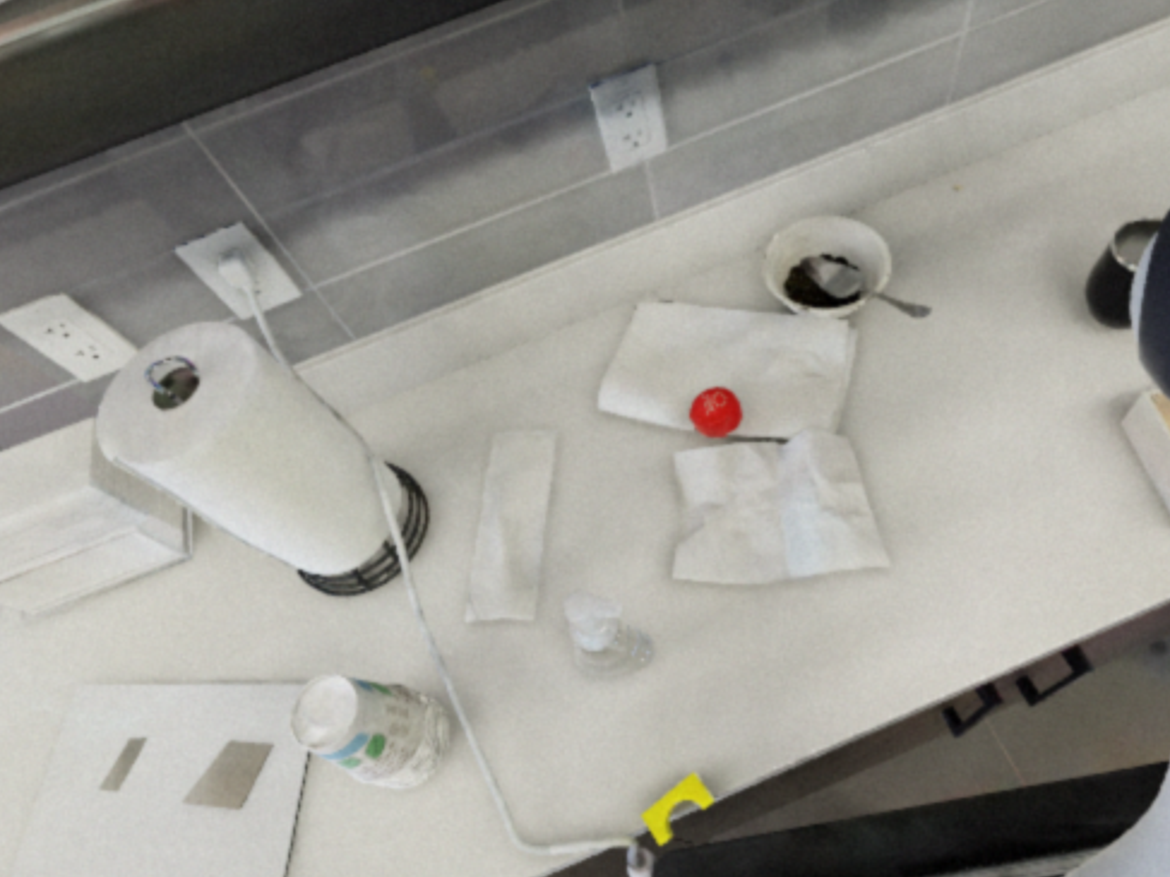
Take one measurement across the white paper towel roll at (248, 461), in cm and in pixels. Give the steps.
Physical span ≈ 16.4 cm
Opposite edges: (209, 523), (298, 382)
Span in the image = √((298 − 209)² + (523 − 382)²) = 167 px
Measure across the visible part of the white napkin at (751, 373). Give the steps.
Physical span ≈ 28.5 cm
Opposite edges: (613, 358), (847, 384)
Span in the image = √((847 − 613)² + (384 − 358)²) = 235 px
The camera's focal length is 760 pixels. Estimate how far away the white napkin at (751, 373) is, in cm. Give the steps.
Distance = focal length × physical span ÷ span in the image = 760 × 28.5 ÷ 235 = 92.2 cm
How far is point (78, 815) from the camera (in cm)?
79.1
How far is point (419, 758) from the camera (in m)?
0.718
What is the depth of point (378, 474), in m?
0.804
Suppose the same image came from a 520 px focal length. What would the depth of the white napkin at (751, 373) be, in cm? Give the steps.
Distance = focal length × physical span ÷ span in the image = 520 × 28.5 ÷ 235 = 63.1 cm
